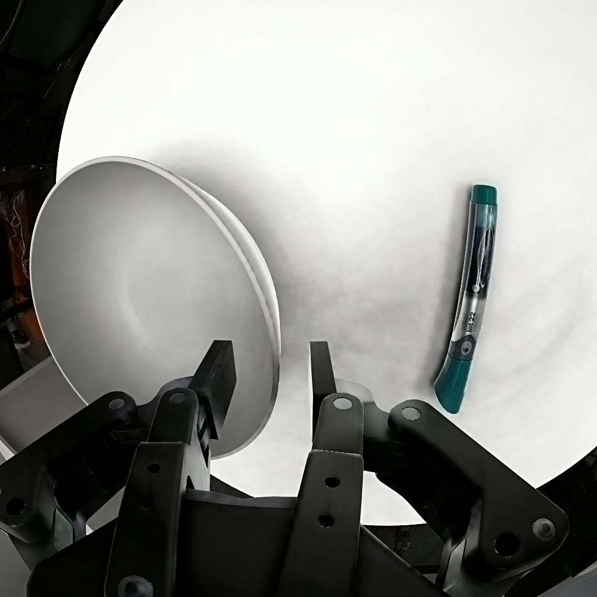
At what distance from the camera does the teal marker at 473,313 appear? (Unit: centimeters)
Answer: around 13.7 cm
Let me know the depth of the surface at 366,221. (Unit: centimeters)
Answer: around 15.0 cm
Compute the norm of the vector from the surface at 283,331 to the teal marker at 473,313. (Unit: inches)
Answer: around 4.4 in
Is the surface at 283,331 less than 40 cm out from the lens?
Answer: yes
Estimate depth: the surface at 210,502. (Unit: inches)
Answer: around 1.9 in
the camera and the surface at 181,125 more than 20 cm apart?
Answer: no
